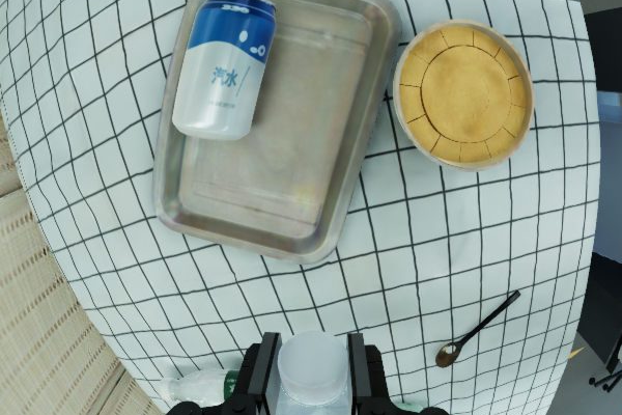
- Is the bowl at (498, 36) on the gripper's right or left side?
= right
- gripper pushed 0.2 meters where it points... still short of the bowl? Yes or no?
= no
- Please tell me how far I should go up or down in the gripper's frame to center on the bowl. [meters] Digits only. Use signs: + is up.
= +0.168
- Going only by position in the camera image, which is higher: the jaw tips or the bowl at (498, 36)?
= the bowl at (498, 36)
